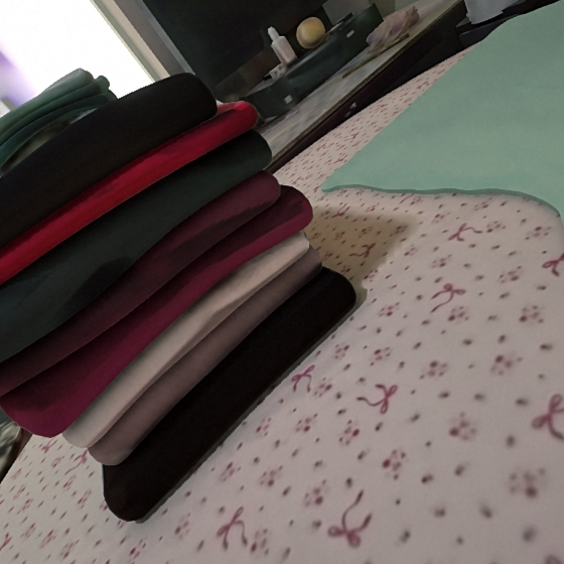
Prompt: What's the camera's distance to the folded pale pink shirt near 242,282? In cm, please. Answer in a sentence.
Response: Its depth is about 37.0 centimetres.

Prompt: Which object has the greater depth, the folded dark teal shirt near 144,218 or point 69,501? Answer in a sentence.
Response: That's point 69,501.

Prompt: What's the distance between the folded black shirt near 119,119 and point 488,18? In cm, please. Tell me briefly.
Response: approx 83.1 centimetres

Prompt: Straight-line distance, the folded dark teal shirt near 144,218 to the folded pale pink shirt near 242,282? In cm, please. Tell me briefly.
Response: ~9.8 centimetres

